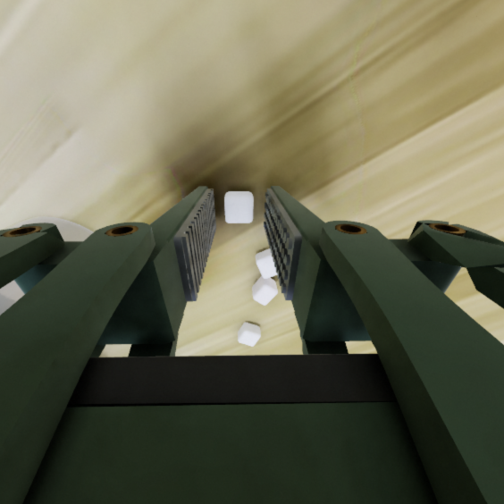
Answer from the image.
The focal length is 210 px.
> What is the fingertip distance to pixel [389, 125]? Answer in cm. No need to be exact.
9 cm
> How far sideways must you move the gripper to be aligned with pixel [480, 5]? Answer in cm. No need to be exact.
right: 10 cm
